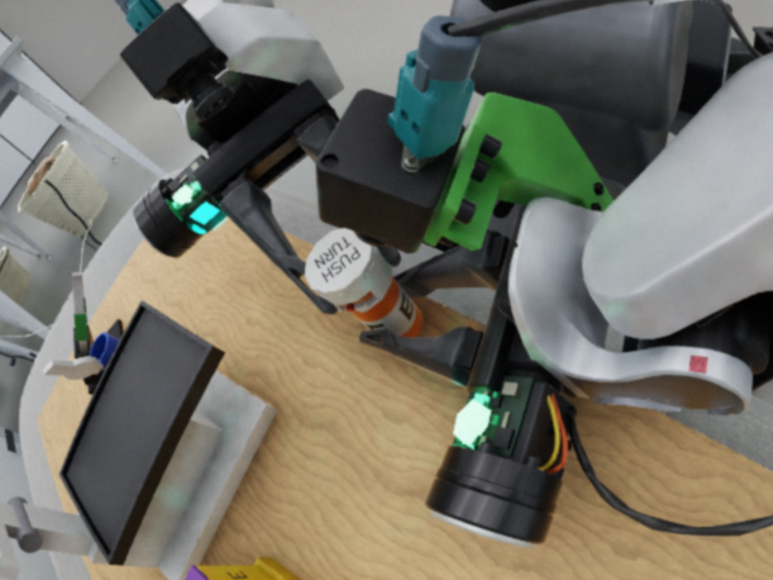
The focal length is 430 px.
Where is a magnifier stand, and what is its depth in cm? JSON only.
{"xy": [129, 453], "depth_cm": 18.9}
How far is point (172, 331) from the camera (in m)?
0.213
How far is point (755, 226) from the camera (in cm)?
6.1
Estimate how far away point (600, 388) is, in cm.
12.1
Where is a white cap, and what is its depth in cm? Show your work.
Location: (338, 258)
Edge pixels: (314, 245), (383, 298)
Size in the image = √((383 − 314)² + (298 − 245)²) = 87 px
True size ≈ 3.8 cm
Distance from the camera = focal length × true size / size in the image = 430 × 3.8 / 87 = 18.8 cm
